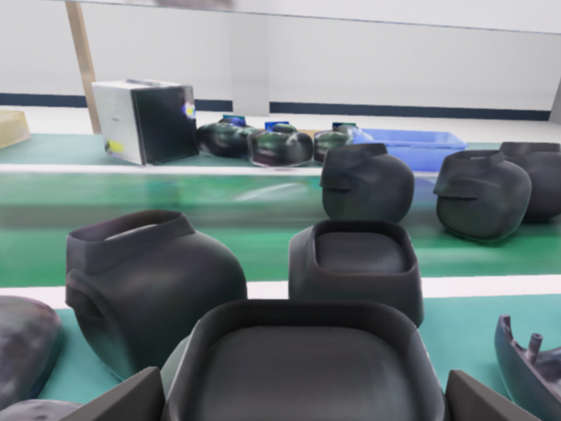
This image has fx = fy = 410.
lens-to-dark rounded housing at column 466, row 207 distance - 525 millimeters
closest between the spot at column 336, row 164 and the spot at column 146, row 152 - the spot at column 336, row 164
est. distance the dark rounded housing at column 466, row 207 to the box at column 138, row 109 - 586 millimeters
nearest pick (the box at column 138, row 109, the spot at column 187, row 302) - the spot at column 187, row 302
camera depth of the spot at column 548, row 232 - 567 millimeters
